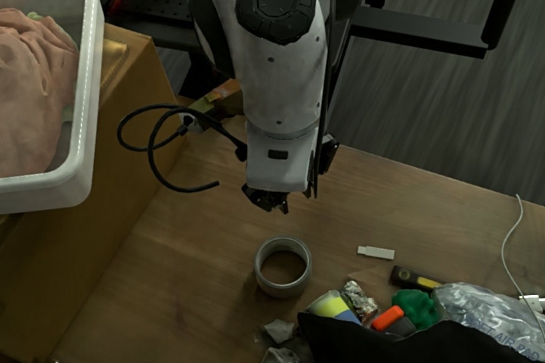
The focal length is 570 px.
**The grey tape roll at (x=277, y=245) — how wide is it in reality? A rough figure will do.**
around 3 inches

